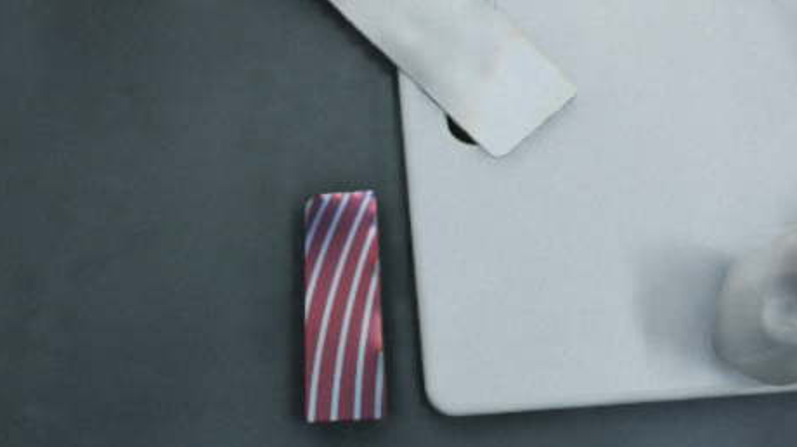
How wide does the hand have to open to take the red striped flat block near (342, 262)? 2.5 centimetres.
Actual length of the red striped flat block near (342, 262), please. 7.6 centimetres.
